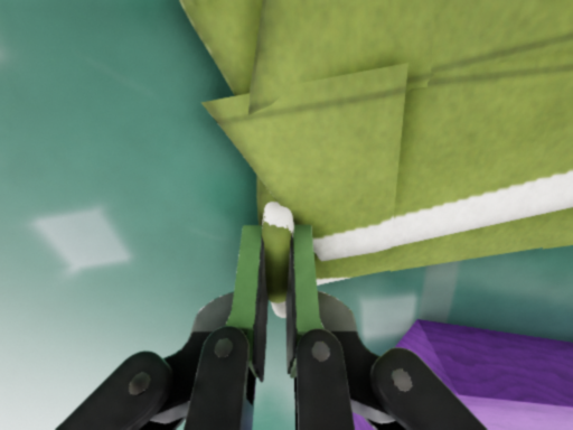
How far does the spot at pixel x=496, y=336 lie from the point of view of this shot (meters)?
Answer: 0.145
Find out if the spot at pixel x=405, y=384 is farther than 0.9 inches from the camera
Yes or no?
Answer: yes
